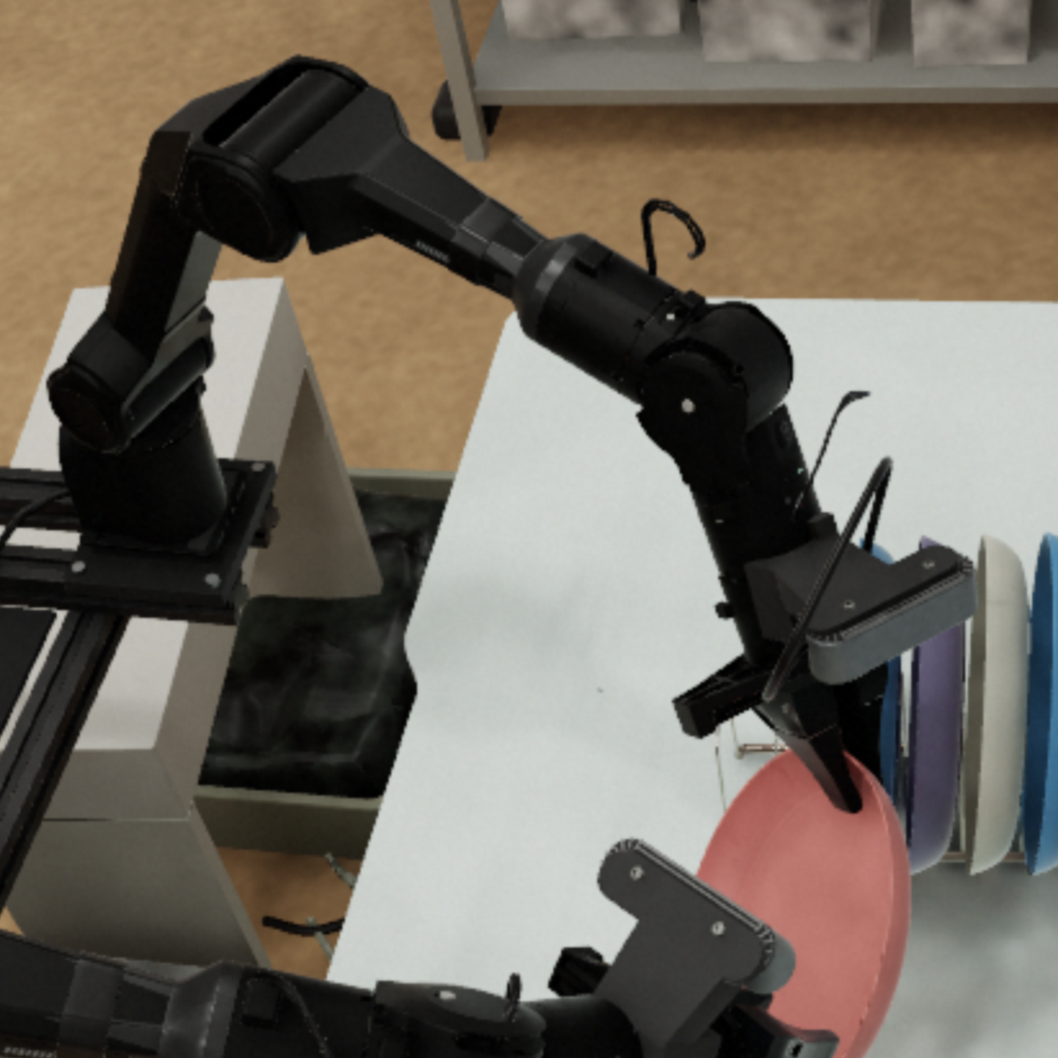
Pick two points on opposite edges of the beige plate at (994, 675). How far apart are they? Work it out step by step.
Real size ≈ 18.3 cm
Edges: (997, 538), (997, 862)
Size in pixels = 862 - 538 = 324 px
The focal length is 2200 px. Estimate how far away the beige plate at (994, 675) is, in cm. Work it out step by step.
Distance = focal length * real size / size in pixels = 2200 * 18.3 / 324 = 124.3 cm
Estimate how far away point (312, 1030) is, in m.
0.763
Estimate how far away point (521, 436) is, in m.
1.637
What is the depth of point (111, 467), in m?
1.392
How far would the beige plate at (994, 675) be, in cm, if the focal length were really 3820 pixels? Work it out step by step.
Distance = focal length * real size / size in pixels = 3820 * 18.3 / 324 = 215.8 cm
